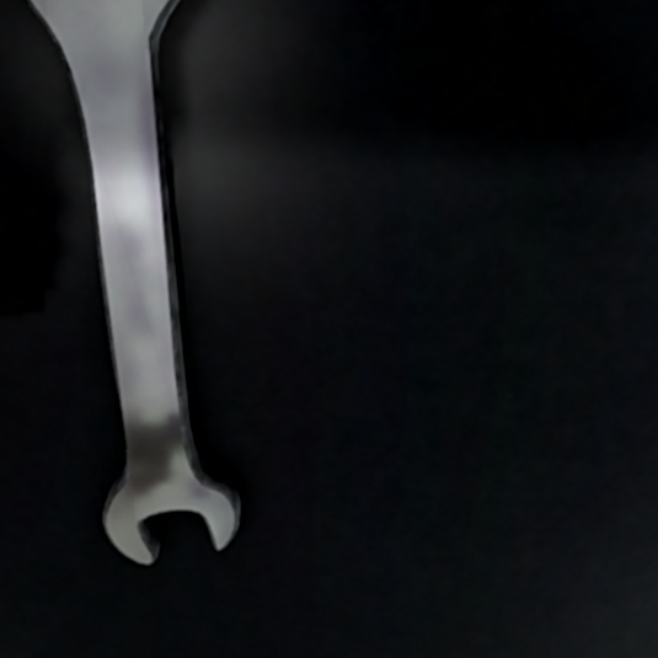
Estimate the distance that separates point (0,434) and point (114,91).
A) 9.4 cm
B) 4.4 cm
C) 6.4 cm
D) 3.0 cm
C) 6.4 cm
Length of the straight line joining point (63,609) and point (459,458)?
A) 4.3 cm
B) 8.4 cm
C) 2.2 cm
B) 8.4 cm
Of point (194,630) and point (240,32), which sits deeper in the scene?
A) point (240,32)
B) point (194,630)
B) point (194,630)
Which sits in front relative to the camera, point (63,609) or point (114,91)?
A) point (114,91)
B) point (63,609)
A) point (114,91)
Check whether point (515,616) lies at a greater depth than point (459,458).
A) No
B) Yes
B) Yes
